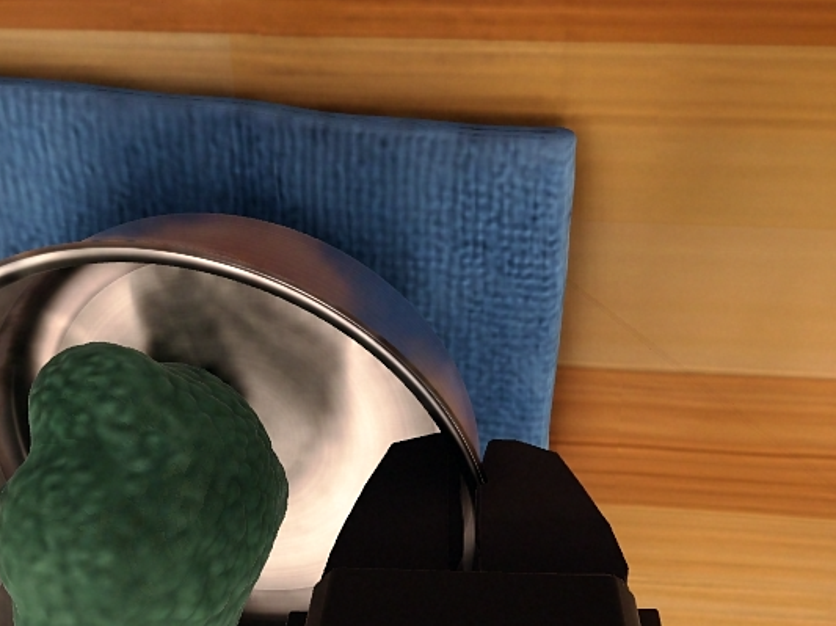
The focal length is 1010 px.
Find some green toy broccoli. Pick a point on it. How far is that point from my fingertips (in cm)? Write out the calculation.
Where the fingertips would meet: at (473, 494), depth ~ 16.2 cm
Green toy broccoli: at (104, 507), depth ~ 13.4 cm
Ahead = object depth - fingertip depth = 13.4 - 16.2 = -2.8 cm
Right of the fingertips ~ -4.9 cm
Down from the fingertips ~ -0.3 cm
Distance = sqrt(ahead**2 + right**2 + down**2) = sqrt((-2.8)**2 + (-4.9)**2 + (-0.3)**2) = 5.7 cm
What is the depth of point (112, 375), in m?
0.142
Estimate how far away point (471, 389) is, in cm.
18.4
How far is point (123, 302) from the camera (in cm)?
16.8
